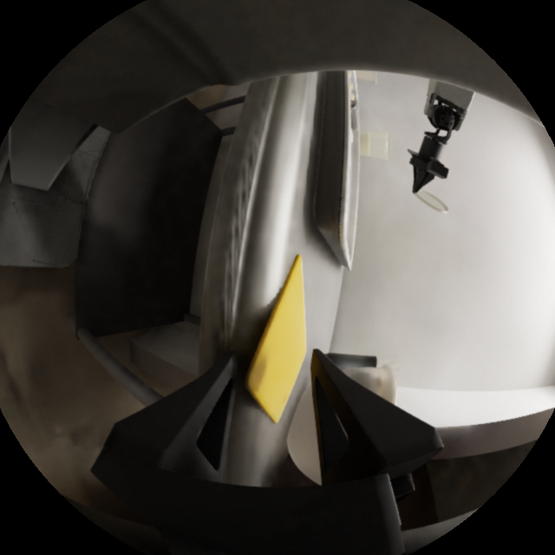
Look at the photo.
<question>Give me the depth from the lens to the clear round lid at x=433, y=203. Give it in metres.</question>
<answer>Approximately 0.428 m</answer>
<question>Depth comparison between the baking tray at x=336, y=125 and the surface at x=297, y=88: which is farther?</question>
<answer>The baking tray at x=336, y=125</answer>
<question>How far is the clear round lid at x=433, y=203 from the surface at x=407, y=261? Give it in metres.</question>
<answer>Approximately 0.288 m</answer>
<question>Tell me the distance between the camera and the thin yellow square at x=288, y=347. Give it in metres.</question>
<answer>Approximately 0.147 m</answer>
